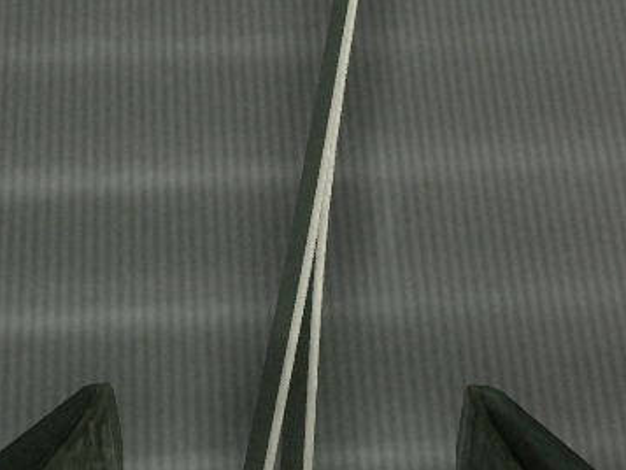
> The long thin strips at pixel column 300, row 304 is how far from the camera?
About 0.099m from the camera.
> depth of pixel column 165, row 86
0.113m.
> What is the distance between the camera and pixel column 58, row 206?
Depth: 0.108m.
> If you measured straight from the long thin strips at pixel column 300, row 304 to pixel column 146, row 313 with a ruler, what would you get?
The distance is about 0.025m.
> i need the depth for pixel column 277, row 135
Close to 0.112m.
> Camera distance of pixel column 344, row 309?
Pixel column 344, row 309 sits about 0.107m away.
